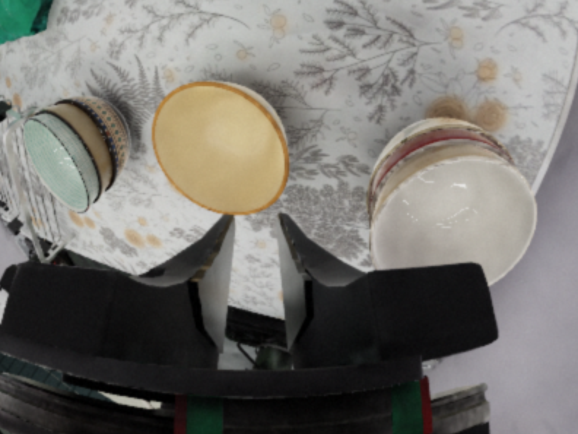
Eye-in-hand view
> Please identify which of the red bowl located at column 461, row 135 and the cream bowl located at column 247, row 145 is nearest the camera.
the red bowl
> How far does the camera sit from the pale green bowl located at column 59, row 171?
260 mm
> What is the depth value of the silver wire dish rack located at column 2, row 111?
216 mm
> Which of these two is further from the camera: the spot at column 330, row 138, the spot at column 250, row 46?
the spot at column 330, row 138
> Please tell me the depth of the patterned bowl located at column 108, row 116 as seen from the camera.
234 mm
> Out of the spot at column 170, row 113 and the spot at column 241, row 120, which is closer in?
the spot at column 170, row 113
